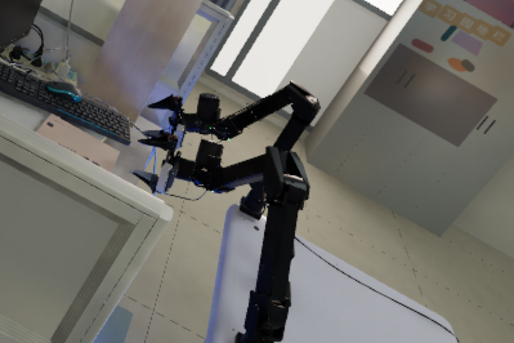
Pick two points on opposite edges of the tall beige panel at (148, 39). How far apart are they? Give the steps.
Physical span: about 20.5 cm
Opposite edges: (114, 21), (173, 53)
Span in pixels = sqrt((173 - 114)^2 + (53 - 21)^2) = 67 px
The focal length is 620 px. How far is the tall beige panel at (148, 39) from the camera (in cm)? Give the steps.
Depth = focal length * physical span / span in pixels = 620 * 20.5 / 67 = 189.7 cm
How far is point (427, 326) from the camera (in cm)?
183.8
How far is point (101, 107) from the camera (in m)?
1.819
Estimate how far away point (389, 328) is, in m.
1.728
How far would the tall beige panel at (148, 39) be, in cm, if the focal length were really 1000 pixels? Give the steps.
Depth = focal length * physical span / span in pixels = 1000 * 20.5 / 67 = 306.0 cm
